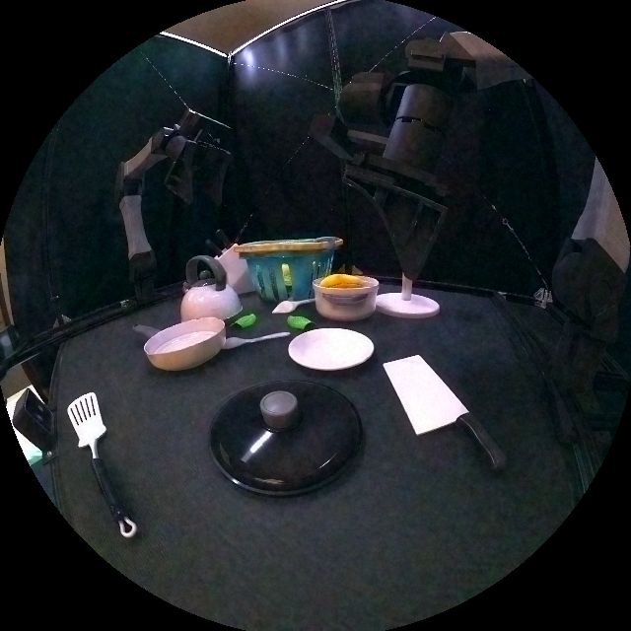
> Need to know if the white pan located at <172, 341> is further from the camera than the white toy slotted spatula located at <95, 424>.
Yes.
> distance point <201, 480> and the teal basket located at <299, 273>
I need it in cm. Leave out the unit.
35.9
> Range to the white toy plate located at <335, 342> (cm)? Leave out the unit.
28.5
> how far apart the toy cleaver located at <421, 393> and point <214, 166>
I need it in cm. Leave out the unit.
53.4
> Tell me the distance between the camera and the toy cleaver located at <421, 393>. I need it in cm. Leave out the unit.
17.5
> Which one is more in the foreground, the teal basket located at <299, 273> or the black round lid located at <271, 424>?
black round lid
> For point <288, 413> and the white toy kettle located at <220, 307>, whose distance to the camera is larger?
white toy kettle located at <220, 307>
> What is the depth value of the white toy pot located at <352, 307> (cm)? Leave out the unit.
33.9
